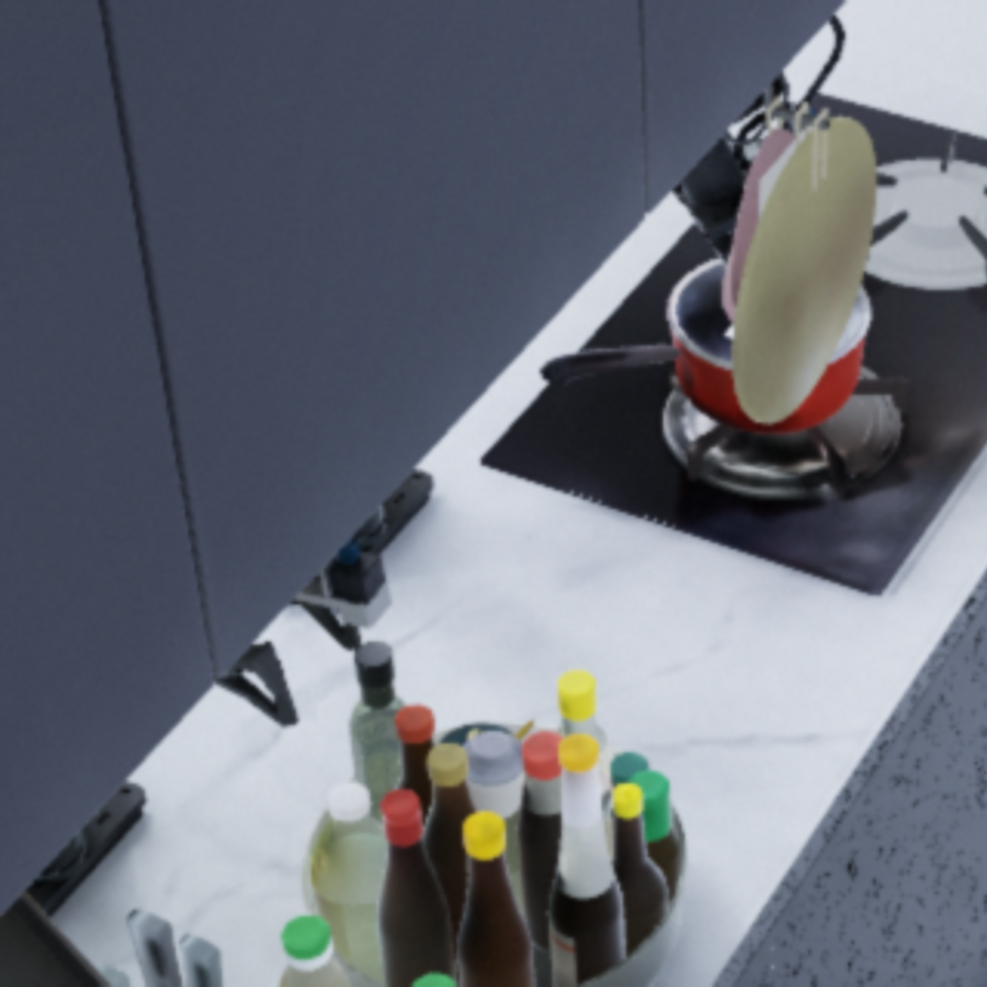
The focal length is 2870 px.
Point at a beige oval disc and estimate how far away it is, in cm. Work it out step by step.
Pixel: (800, 251)
Edge pixels: (754, 419), (853, 120)
Size in the image = √((853 - 754)² + (419 - 120)²) = 315 px
Real size ≈ 22.2 cm
Depth = focal length × real size / size in the image = 2870 × 22.2 / 315 = 202.3 cm
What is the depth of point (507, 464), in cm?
276.6
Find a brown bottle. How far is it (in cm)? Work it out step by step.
Pixel: (507, 951)
Edge pixels: (459, 923), (523, 918)
Size in the image = √((523 - 459)² + (923 - 918)²) = 64 px
Real size ≈ 4.7 cm
Depth = focal length × real size / size in the image = 2870 × 4.7 / 64 = 210.8 cm
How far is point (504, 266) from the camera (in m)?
1.576
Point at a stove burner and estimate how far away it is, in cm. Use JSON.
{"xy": [868, 387], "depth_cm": 280.0}
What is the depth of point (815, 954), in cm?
252.6
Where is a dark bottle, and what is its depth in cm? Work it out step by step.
Pixel: (411, 911)
Edge pixels: (376, 917), (447, 908)
Size in the image = √((447 - 376)² + (917 - 908)²) = 72 px
Real size ≈ 5.2 cm
Depth = focal length × real size / size in the image = 2870 × 5.2 / 72 = 207.3 cm
